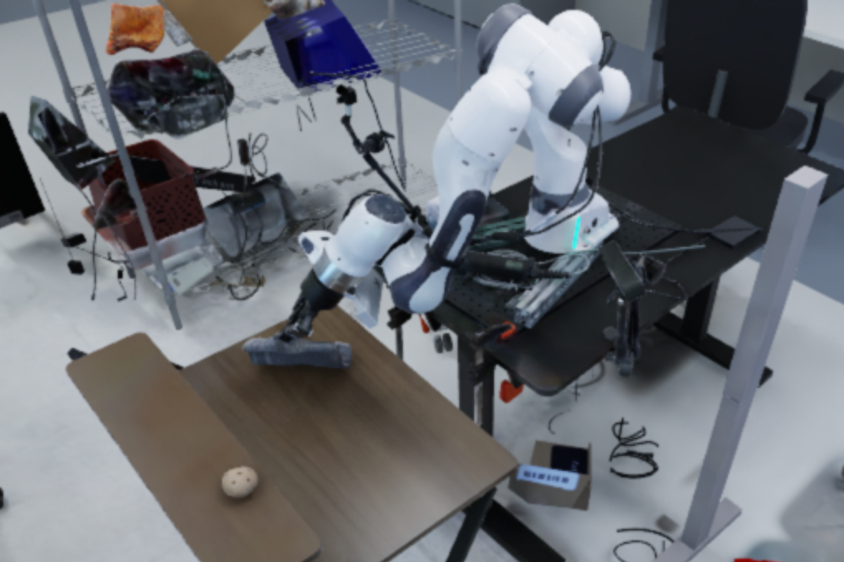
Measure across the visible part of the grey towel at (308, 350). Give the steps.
True span ≈ 21.7 cm
Opposite edges: (242, 347), (351, 352)
Apparent span = sqrt((351 - 242)^2 + (352 - 347)^2) = 109 px
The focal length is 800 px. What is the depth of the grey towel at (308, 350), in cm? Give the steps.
Depth = focal length * true span / apparent span = 800 * 21.7 / 109 = 159.3 cm
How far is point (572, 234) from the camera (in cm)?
172.3
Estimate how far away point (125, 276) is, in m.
3.011
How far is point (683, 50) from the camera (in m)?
2.756
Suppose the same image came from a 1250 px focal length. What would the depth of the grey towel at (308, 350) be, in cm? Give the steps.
Depth = focal length * true span / apparent span = 1250 * 21.7 / 109 = 248.9 cm
